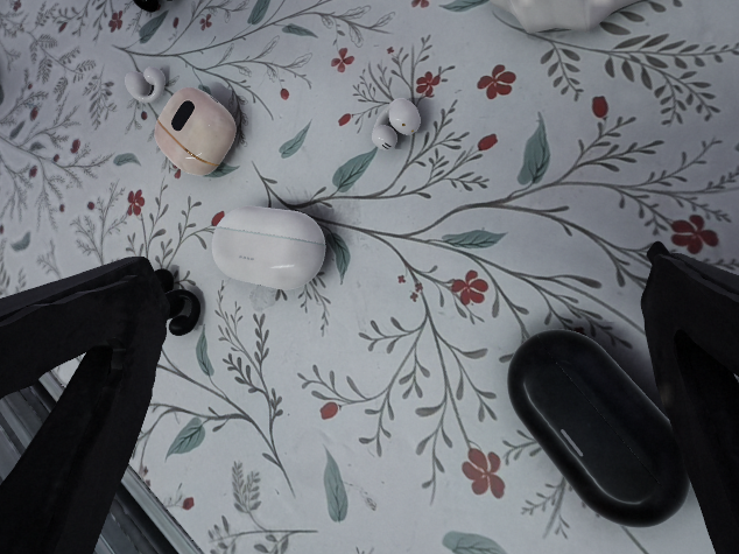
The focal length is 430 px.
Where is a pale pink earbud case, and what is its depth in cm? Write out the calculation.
Pixel: (185, 114)
Opposite edges: (162, 110), (227, 153)
Span in the image = sqrt((227 - 162)^2 + (153 - 110)^2) = 78 px
Real span ≈ 4.8 cm
Distance from the camera = focal length * real span / span in the image = 430 * 4.8 / 78 = 26.5 cm
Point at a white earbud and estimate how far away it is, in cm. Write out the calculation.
Pixel: (403, 116)
Opposite edges: (371, 139), (416, 107)
Span in the image = sqrt((416 - 371)^2 + (139 - 107)^2) = 55 px
Real span ≈ 2.6 cm
Distance from the camera = focal length * real span / span in the image = 430 * 2.6 / 55 = 20.3 cm
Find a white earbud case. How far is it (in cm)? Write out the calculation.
Pixel: (253, 240)
Opposite edges: (263, 285), (274, 208)
Span in the image = sqrt((274 - 263)^2 + (285 - 208)^2) = 78 px
Real span ≈ 3.9 cm
Distance from the camera = focal length * real span / span in the image = 430 * 3.9 / 78 = 21.5 cm
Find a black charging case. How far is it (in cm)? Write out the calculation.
Pixel: (605, 456)
Opposite edges: (553, 463), (644, 393)
Span in the image = sqrt((644 - 553)^2 + (463 - 393)^2) = 115 px
Real span ≈ 3.8 cm
Distance from the camera = focal length * real span / span in the image = 430 * 3.8 / 115 = 14.2 cm
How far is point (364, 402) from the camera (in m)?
0.199
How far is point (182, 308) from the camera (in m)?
0.251
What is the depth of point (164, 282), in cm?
25.5
